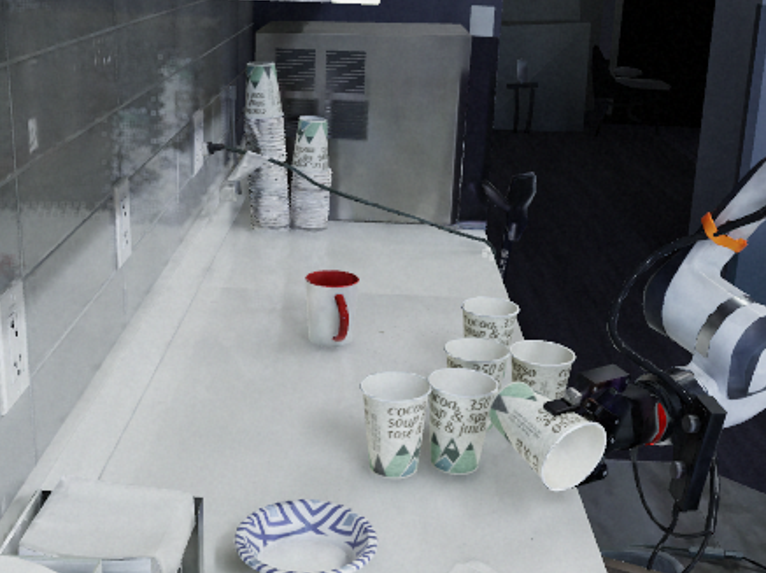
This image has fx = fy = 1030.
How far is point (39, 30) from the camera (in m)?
1.019
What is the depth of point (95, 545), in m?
0.892
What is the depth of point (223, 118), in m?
2.297
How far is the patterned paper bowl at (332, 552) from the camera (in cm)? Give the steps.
Real span ≈ 14.8 cm
Edges: (234, 546), (378, 546)
Apparent span = 378 − 234 = 144 px
Distance from the camera = focal length × real span / apparent span = 1030 × 14.8 / 144 = 105.9 cm
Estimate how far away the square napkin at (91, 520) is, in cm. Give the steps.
Real span ≈ 13.7 cm
Edges: (38, 511), (188, 537)
Apparent span = √((188 − 38)² + (537 − 511)²) = 152 px
Distance from the camera = focal length × real span / apparent span = 1030 × 13.7 / 152 = 92.8 cm
